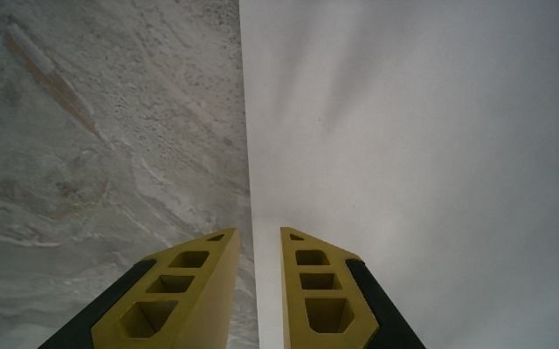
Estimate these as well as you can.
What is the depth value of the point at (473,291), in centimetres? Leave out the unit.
12.9
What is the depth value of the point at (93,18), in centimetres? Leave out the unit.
8.6
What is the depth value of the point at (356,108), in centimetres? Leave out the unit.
9.3
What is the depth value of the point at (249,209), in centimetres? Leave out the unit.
11.5
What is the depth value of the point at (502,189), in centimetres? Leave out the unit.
10.5
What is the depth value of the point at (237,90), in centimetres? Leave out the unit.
9.4
